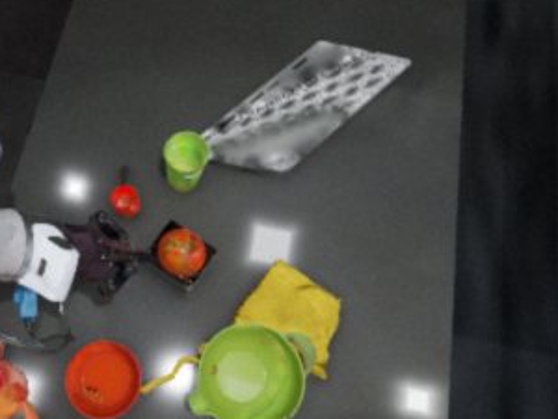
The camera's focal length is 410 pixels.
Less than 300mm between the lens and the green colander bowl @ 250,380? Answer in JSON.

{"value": false}

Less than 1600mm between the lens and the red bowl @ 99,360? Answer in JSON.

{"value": true}

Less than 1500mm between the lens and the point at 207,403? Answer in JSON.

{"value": true}

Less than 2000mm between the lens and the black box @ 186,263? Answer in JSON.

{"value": true}

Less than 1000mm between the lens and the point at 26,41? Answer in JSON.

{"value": false}

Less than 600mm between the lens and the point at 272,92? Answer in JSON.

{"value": false}

